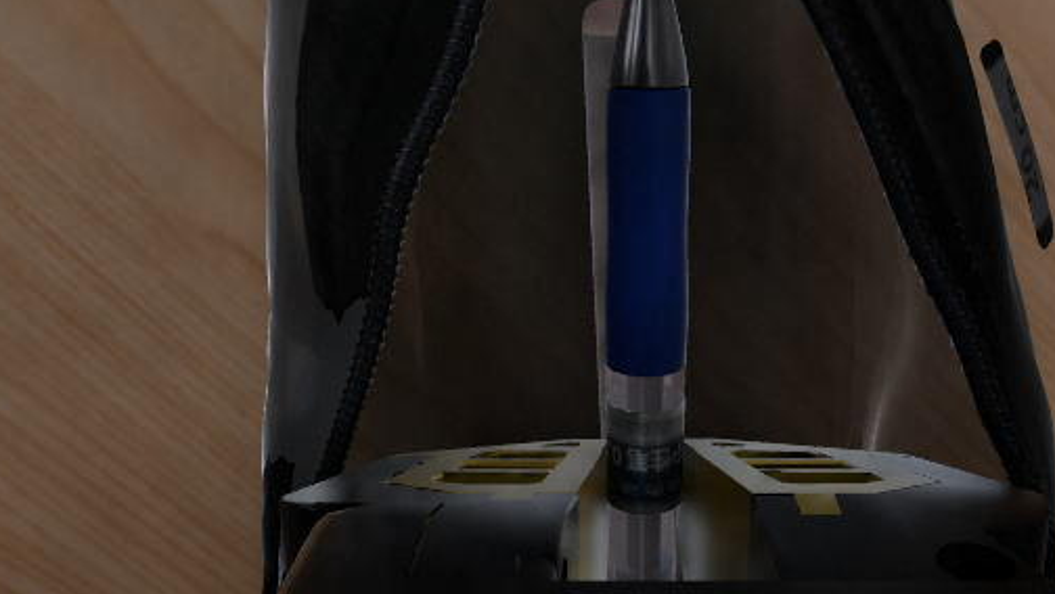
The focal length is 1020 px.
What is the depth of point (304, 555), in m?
0.073
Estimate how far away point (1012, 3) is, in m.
0.168
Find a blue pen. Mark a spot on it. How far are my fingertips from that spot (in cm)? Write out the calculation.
Where the fingertips would meet: pixel (643, 481), depth ≈ 15.2 cm
Blue pen: pixel (637, 132), depth ≈ 12.8 cm
Forward = object depth - fingertip depth = 12.8 - 15.2 = -2.4 cm
Right of the fingertips ≈ -0.1 cm
Down from the fingertips ≈ -4.9 cm
Total distance = sqrt(forward^2 + right^2 + down^2) = sqrt((-2.4)^2 + (-0.1)^2 + (-4.9)^2) = 5.5 cm
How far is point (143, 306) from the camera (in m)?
0.181
